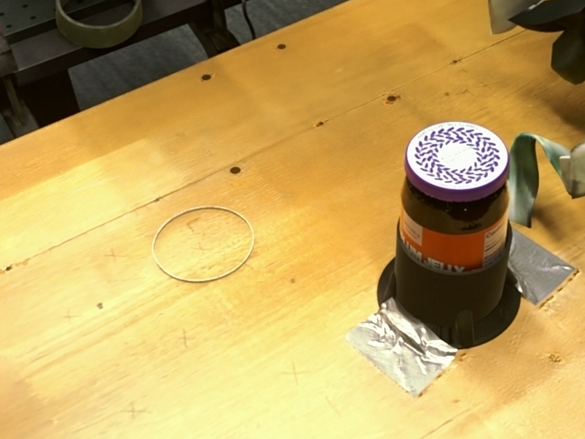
Operator: How far from the camera would you say the elastic band at (210,280) is?
Robot: about 74.5 centimetres
Operator: How far from the camera would you say the open ring at (128,24) is?
Robot: about 99.4 centimetres
Operator: How far from the camera would you say the black cup holder at (474,315) is?
Robot: about 68.2 centimetres
Operator: How far from the camera would you say the spot at pixel (378,303) is?
Robot: about 71.7 centimetres
